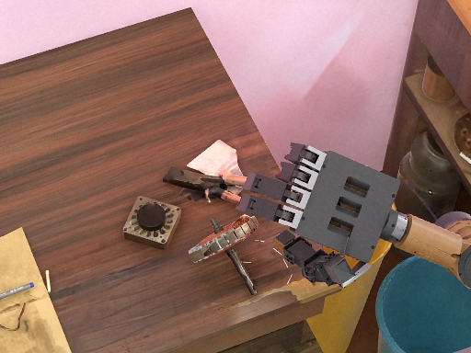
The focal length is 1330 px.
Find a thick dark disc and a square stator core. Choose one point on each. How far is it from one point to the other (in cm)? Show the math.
Thick dark disc: at (149, 219), depth ≈ 214.6 cm
Square stator core: at (145, 238), depth ≈ 214.2 cm
Gap in the image plane ≈ 3.2 cm
Depth gap = 214.6 − 214.2 = 0.4 cm
Distance = √(gap in the image plane² + depth gap²) = √(3.2² + 0.4²) = 3.2 cm
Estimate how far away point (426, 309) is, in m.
2.885
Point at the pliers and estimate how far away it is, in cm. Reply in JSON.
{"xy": [212, 184], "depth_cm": 221.7}
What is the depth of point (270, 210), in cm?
183.5
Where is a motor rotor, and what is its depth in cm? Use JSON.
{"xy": [229, 238], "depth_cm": 204.8}
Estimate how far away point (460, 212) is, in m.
2.015
